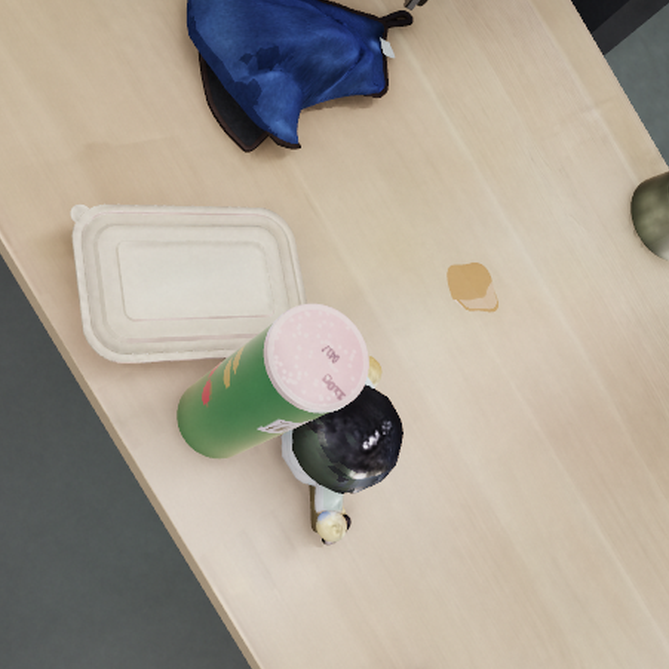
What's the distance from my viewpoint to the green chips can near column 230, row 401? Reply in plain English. Somewhere near 24 inches.
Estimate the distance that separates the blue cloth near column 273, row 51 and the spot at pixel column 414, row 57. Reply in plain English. roughly 8 inches
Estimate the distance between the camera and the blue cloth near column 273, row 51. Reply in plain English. The blue cloth near column 273, row 51 sits about 31 inches away.
